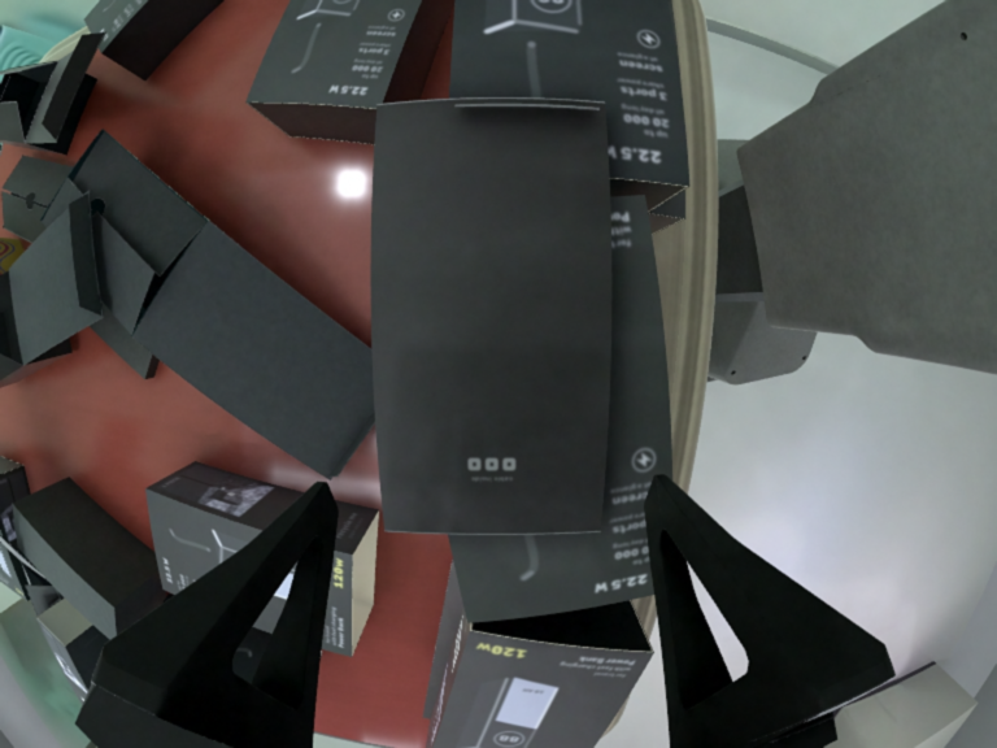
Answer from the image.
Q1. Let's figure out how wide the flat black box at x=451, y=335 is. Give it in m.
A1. 0.086

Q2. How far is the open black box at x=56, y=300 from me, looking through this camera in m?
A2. 0.213

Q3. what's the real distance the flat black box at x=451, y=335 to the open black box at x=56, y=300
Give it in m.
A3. 0.332

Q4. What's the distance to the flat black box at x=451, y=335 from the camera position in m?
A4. 0.153

